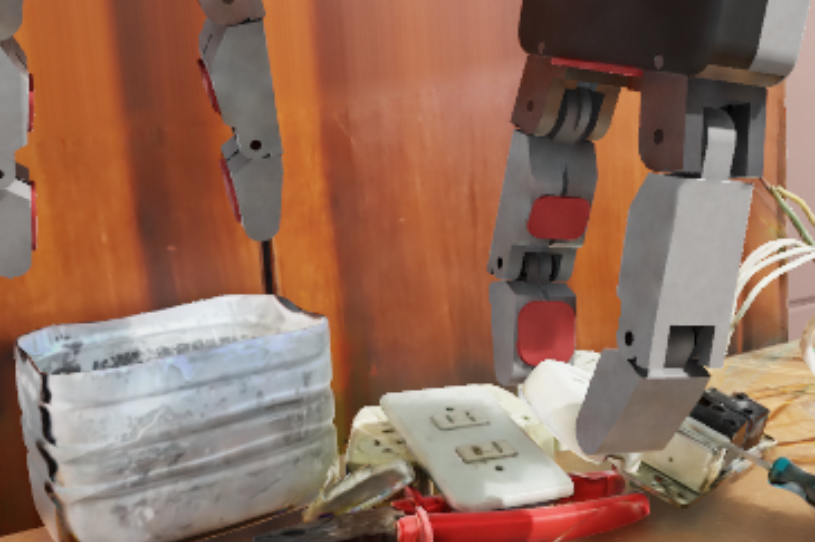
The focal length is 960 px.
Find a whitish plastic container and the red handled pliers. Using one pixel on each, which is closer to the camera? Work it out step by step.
Whitish plastic container: at (141, 456), depth: about 47.6 cm
Red handled pliers: at (599, 494), depth: about 53.0 cm
Depths: 47.6 < 53.0
Closer to the camera: whitish plastic container
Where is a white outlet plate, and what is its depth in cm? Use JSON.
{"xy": [474, 451], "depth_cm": 52.9}
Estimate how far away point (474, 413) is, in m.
0.57
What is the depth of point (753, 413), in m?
0.55
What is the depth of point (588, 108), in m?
0.44
